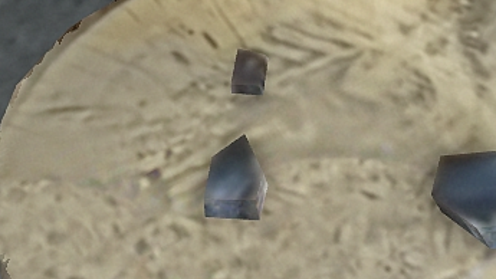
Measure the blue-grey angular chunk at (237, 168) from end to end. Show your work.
True span ≈ 3.9 cm
Edge pixels: (234, 218), (239, 138)
Span in pixels = √((239 − 234)² + (218 − 138)²) = 80 px
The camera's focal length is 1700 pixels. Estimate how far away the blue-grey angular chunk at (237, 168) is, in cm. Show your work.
Depth = focal length × true span / span in pixels = 1700 × 3.9 / 80 = 82.9 cm
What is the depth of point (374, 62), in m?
0.819
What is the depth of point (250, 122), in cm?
80.8
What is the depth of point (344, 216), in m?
0.783
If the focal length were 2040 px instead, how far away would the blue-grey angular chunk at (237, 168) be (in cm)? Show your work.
Depth = focal length × true span / span in pixels = 2040 × 3.9 / 80 = 99.5 cm
